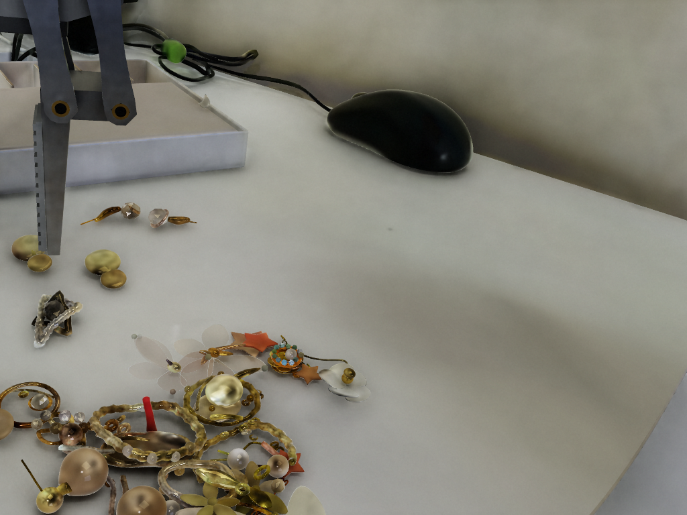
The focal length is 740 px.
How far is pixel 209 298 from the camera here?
0.330m

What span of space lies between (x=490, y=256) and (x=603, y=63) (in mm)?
181

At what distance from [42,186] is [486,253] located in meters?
0.235

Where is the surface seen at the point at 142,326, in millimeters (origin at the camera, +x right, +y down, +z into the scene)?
(-82, 28, 303)

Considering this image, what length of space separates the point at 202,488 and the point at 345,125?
342 millimetres

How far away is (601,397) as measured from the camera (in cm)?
31.1

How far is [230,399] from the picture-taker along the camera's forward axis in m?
0.263

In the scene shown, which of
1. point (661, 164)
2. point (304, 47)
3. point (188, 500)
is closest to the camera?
point (188, 500)

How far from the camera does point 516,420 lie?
28.9cm

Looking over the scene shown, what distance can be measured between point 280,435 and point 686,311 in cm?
24.6

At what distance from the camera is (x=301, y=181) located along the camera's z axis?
18.15 inches

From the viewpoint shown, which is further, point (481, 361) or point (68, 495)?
point (481, 361)

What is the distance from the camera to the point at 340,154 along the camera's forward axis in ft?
1.682

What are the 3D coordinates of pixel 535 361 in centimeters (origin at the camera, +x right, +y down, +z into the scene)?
(8.4, 4.6, 32.7)

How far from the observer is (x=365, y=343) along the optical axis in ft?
1.044

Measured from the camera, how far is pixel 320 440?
0.859 feet

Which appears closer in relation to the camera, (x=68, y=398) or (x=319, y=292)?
(x=68, y=398)

